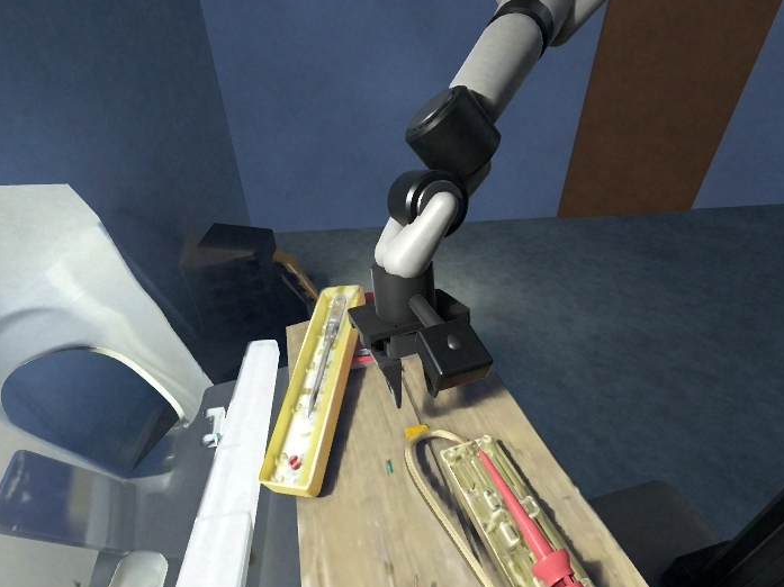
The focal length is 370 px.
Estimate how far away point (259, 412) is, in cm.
46.4
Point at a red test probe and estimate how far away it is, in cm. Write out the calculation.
Pixel: (557, 569)
Endpoints: (540, 580), (570, 561)
Span in the image = sqrt((570 - 540)**2 + (580 - 561)**2) = 36 px
True span ~ 2.5 cm
Distance = focal length * true span / span in the image = 370 * 2.5 / 36 = 25.7 cm
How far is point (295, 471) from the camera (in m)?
0.37
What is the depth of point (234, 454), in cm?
41.7
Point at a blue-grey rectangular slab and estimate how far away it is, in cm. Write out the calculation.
Pixel: (74, 496)
Endpoints: (55, 543), (69, 463)
Span in the image = sqrt((69 - 55)**2 + (543 - 463)**2) = 81 px
True span ~ 7.1 cm
Distance = focal length * true span / span in the image = 370 * 7.1 / 81 = 32.4 cm
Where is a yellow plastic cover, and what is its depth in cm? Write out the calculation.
Pixel: (295, 420)
Endpoints: (290, 381), (343, 394)
Span in the image = sqrt((343 - 290)**2 + (394 - 381)**2) = 55 px
True span ~ 6.5 cm
Distance = focal length * true span / span in the image = 370 * 6.5 / 55 = 43.7 cm
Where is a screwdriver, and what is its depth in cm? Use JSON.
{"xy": [329, 344], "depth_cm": 48.3}
